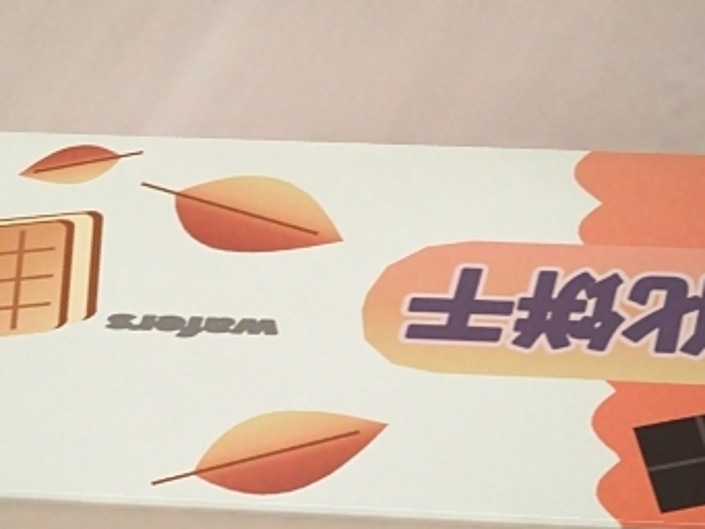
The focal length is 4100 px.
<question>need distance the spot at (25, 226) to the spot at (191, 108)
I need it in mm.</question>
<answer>127</answer>
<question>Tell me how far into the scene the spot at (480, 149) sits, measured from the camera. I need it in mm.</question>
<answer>612</answer>
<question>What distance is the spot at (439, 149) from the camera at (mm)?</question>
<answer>613</answer>
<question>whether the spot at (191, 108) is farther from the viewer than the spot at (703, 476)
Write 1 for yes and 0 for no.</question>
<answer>1</answer>
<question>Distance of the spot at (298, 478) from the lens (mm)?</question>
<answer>553</answer>
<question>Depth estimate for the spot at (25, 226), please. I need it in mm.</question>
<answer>607</answer>
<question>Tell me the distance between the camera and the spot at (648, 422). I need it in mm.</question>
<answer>555</answer>
